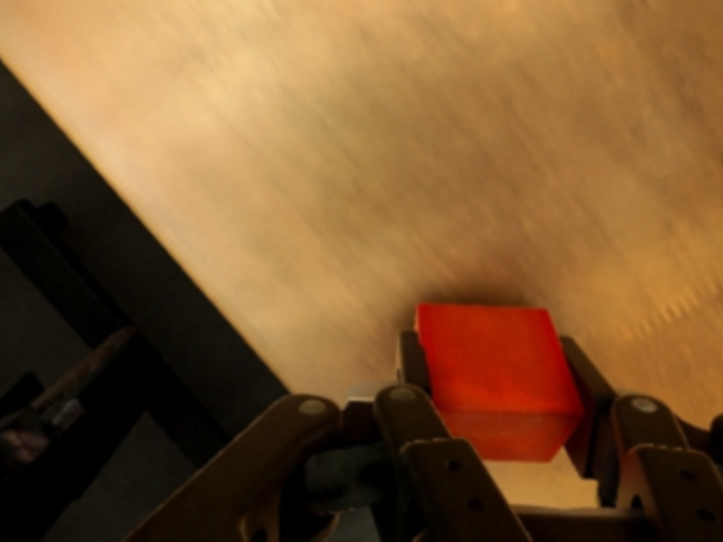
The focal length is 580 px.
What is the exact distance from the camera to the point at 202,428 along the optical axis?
915 millimetres

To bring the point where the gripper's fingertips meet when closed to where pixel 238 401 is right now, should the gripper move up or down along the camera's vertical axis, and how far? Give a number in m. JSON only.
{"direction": "down", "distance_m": 0.202}

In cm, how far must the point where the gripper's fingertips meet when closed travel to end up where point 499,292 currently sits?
2.3

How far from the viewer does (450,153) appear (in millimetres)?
163

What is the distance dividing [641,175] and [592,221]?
0.018 m

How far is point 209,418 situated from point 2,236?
39.7 centimetres

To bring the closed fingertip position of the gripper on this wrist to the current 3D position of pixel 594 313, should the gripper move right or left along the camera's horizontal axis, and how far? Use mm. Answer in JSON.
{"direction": "right", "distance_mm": 38}

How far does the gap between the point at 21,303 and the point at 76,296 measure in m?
0.183

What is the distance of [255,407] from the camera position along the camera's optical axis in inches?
40.16

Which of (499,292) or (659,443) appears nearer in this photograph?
(659,443)

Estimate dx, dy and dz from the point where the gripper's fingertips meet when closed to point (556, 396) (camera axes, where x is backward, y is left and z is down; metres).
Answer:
(0.030, -0.012, 0.004)

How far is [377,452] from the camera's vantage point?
0.375 feet

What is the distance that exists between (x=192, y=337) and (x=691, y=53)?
92.5 centimetres

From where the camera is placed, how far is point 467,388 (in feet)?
0.450

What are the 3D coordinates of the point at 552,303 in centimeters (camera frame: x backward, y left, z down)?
(-17.5, -5.9, 1.0)

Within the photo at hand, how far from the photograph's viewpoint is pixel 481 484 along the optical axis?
3.38 inches

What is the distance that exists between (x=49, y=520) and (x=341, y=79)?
60.8 centimetres

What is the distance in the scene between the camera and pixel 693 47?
0.153 metres

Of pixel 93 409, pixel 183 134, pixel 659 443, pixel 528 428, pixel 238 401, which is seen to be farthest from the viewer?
pixel 238 401

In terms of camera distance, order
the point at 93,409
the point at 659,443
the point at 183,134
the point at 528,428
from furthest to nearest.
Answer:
the point at 93,409, the point at 183,134, the point at 528,428, the point at 659,443

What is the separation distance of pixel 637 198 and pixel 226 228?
120 mm

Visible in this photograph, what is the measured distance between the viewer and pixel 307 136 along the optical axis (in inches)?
6.39

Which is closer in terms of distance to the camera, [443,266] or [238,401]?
[443,266]

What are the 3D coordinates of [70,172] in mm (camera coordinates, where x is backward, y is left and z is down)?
(-906, 444, -151)

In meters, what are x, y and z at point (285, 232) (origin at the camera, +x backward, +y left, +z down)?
(-0.170, 0.022, -0.011)

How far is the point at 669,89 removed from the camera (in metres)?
0.156
